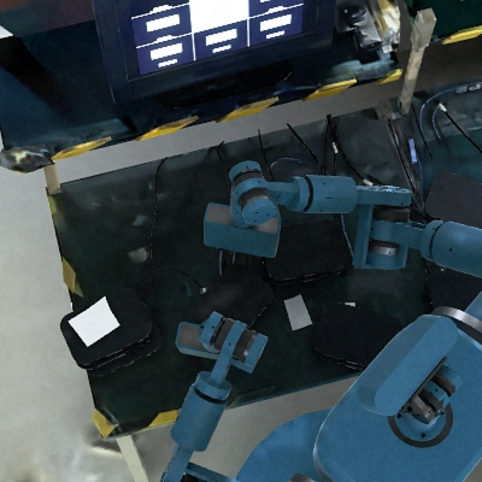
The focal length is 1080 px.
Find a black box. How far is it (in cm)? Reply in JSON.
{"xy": [299, 258], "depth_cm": 215.9}
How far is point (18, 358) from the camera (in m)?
2.962
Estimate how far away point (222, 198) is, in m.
2.281
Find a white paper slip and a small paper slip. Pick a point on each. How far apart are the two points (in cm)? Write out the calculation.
White paper slip: at (104, 319), depth ≈ 209.0 cm
Small paper slip: at (300, 313), depth ≈ 217.3 cm
Offset in the image plane ≈ 38.8 cm
Depth offset = 217.3 - 209.0 = 8.3 cm
Distance = √(offset in the image plane² + depth offset²) = √(38.8² + 8.3²) = 39.7 cm
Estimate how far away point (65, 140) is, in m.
2.188
